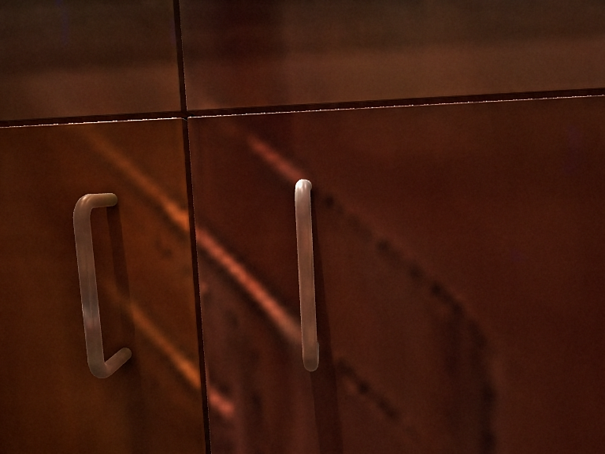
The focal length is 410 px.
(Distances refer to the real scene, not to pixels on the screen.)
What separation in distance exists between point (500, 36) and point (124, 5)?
0.21 meters

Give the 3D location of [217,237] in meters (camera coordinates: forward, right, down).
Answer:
(0.242, -0.051, 0.006)

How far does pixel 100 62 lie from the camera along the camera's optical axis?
0.23 metres

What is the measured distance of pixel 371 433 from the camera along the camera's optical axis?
9.84 inches

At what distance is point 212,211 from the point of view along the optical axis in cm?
24.0

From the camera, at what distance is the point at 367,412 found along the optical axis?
0.25 metres

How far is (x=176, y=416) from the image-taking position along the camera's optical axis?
10.06 inches

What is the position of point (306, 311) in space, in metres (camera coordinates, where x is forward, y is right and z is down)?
(0.205, 0.002, 0.043)

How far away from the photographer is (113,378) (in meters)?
0.26

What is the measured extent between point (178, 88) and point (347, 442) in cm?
23.6

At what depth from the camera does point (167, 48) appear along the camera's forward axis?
23.2 centimetres

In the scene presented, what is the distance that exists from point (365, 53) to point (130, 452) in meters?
0.28

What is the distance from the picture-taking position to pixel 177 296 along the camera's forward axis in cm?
24.7

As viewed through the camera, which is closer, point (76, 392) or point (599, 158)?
point (599, 158)

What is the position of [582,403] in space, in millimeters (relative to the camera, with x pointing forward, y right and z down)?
(241, 167, 105)

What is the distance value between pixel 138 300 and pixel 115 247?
35mm

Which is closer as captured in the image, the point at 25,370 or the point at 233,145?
the point at 233,145

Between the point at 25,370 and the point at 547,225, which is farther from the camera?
the point at 25,370

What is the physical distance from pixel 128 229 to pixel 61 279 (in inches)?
2.11

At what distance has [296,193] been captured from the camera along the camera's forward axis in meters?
0.20

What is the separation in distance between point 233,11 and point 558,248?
0.750 feet
